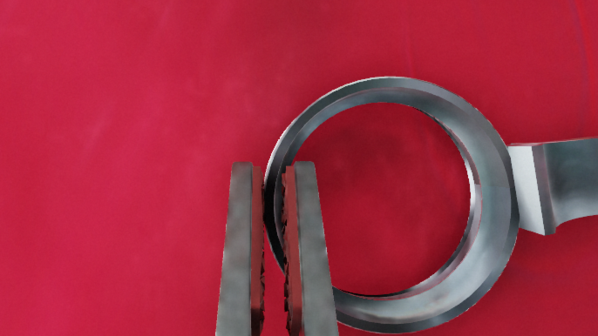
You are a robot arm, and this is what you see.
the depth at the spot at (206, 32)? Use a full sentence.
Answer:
From the viewpoint of this photo, the spot at (206, 32) is 169 millimeters away.
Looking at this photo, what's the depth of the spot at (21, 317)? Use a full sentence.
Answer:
In camera coordinates, the spot at (21, 317) has a depth of 171 millimeters.
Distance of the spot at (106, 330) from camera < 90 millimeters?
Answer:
no
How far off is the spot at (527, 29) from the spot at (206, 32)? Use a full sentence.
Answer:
The vector from the spot at (206, 32) to the spot at (527, 29) has a length of 113 millimeters.
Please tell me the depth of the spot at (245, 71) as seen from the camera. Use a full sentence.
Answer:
The spot at (245, 71) sits 170 millimeters from the camera.
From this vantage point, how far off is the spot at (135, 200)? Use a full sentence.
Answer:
The z-distance from the camera to the spot at (135, 200) is 171 millimeters.
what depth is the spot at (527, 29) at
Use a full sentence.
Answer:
Seen from the camera, the spot at (527, 29) lies at a depth of 172 millimeters.
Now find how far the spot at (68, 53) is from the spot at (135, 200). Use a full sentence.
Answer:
The distance separating the spot at (135, 200) and the spot at (68, 53) is roughly 59 millimeters.
